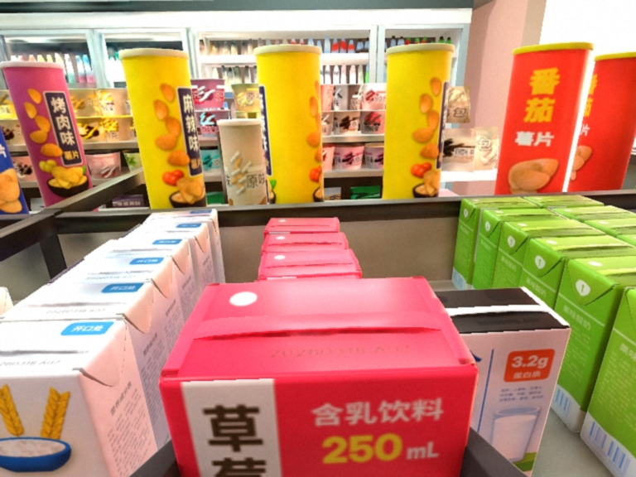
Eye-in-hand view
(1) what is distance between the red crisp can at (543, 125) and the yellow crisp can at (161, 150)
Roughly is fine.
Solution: 44 cm
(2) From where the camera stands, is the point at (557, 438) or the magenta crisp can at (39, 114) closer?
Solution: The point at (557, 438)
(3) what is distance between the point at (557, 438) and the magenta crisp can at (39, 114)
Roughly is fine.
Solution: 65 cm
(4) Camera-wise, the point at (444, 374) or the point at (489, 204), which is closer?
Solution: The point at (444, 374)
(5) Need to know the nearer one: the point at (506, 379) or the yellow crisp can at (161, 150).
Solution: The point at (506, 379)
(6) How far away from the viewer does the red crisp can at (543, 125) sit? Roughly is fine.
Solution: 43 cm
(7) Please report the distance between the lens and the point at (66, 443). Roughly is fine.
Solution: 15 cm
